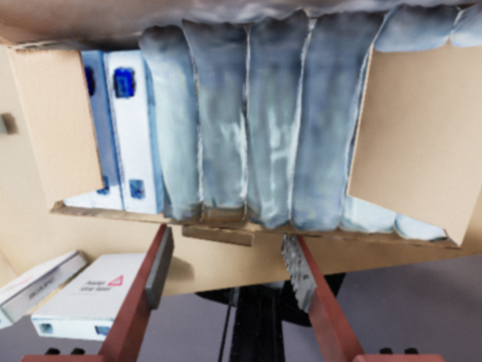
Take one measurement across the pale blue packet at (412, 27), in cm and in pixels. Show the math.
Physical span ≈ 2.4 cm
Edges: (380, 27), (452, 27)
Span in pixels = 452 - 380 = 72 px
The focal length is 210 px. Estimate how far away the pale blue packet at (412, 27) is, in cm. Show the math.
Depth = focal length * physical span / span in pixels = 210 * 2.4 / 72 = 7.0 cm
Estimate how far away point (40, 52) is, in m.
0.10
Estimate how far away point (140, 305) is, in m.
0.09
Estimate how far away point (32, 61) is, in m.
0.10
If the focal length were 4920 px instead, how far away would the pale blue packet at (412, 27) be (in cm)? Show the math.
Depth = focal length * physical span / span in pixels = 4920 * 2.4 / 72 = 164.0 cm
